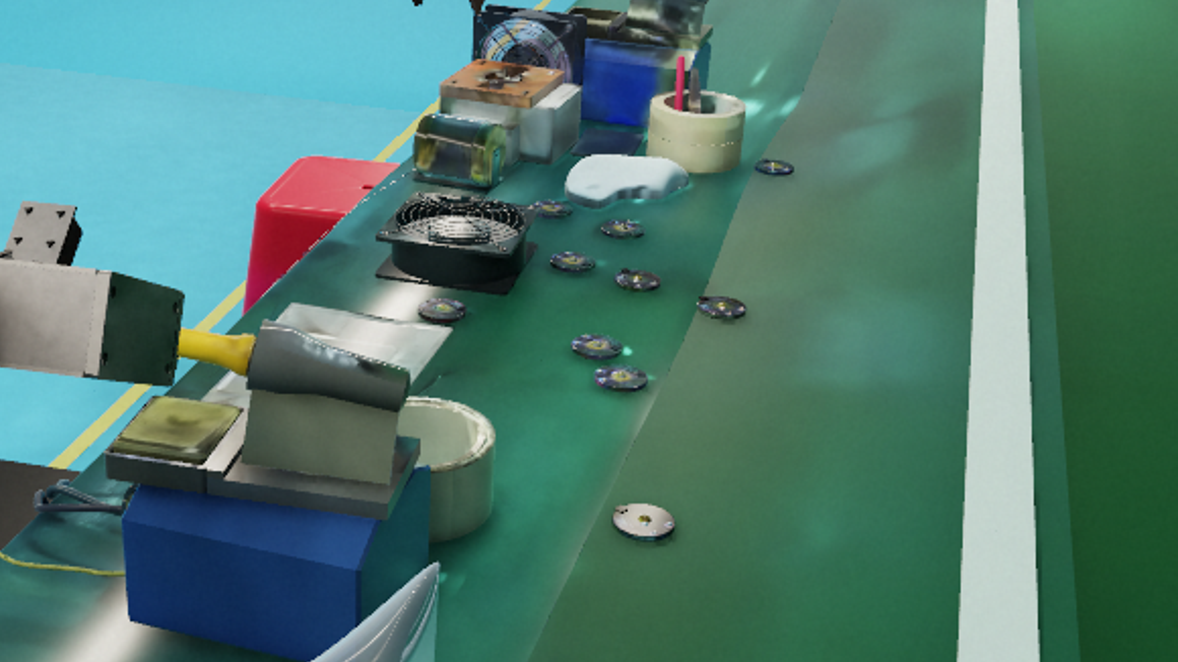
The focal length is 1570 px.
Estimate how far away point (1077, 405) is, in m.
1.175
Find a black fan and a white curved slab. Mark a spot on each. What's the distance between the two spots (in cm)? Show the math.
Black fan: at (474, 232), depth ≈ 137.6 cm
White curved slab: at (610, 181), depth ≈ 155.6 cm
Offset in the image plane ≈ 15.8 cm
Depth offset = 155.6 − 137.6 = 18.0 cm
Distance = √(offset in the image plane² + depth offset²) = √(15.8² + 18.0²) = 24.0 cm
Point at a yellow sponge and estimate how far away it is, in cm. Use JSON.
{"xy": [177, 437], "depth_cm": 89.0}
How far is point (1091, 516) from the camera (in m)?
1.032
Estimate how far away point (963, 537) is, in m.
0.999
